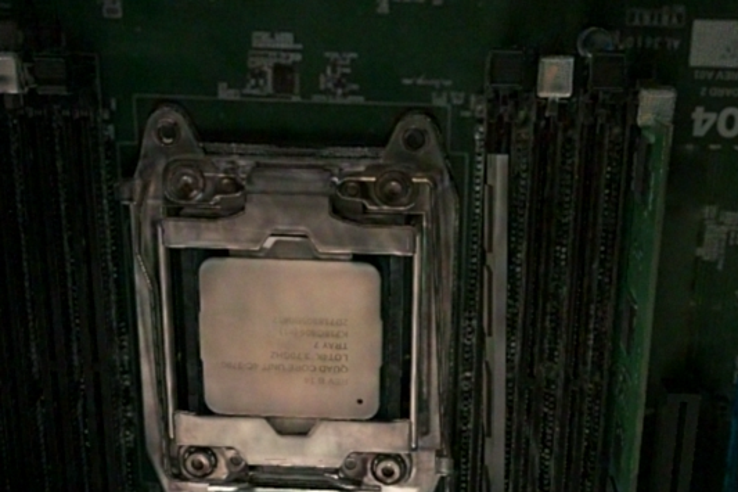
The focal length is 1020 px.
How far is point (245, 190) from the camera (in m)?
0.23
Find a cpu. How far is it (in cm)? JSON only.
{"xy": [280, 311], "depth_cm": 23.7}
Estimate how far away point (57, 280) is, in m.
0.24
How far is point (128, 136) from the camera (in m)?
0.23
